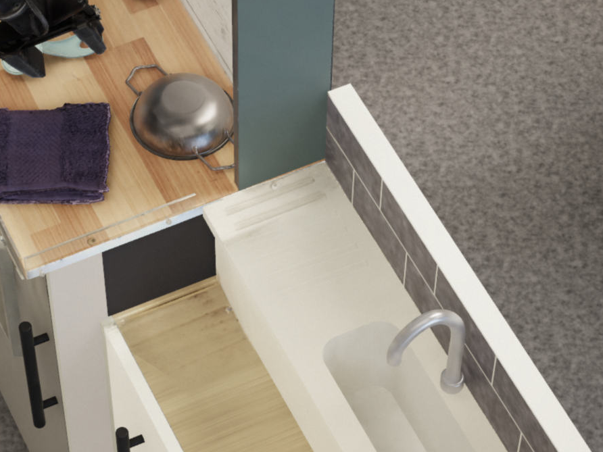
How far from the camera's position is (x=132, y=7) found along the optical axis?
2.11 meters

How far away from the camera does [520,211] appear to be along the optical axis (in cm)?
272.3

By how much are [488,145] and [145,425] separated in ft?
2.97

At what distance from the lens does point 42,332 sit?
2.09 metres

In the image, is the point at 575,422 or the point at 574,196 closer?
the point at 575,422

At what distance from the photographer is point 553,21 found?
2909 millimetres

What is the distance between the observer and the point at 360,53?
2.87m

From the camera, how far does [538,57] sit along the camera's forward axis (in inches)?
113.06

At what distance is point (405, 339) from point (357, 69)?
1.13m

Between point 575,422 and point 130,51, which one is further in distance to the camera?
point 575,422

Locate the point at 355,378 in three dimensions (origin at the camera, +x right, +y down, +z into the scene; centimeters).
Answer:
(4.7, 13.3, 195.1)

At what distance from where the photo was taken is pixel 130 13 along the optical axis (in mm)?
2103

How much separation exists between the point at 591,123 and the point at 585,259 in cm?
21.3

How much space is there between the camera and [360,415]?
6.414 feet

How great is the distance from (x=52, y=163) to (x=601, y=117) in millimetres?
1027

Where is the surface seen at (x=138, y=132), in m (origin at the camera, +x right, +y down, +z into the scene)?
(-0.147, -0.084, 2.012)

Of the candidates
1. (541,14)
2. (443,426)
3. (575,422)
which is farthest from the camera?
(541,14)
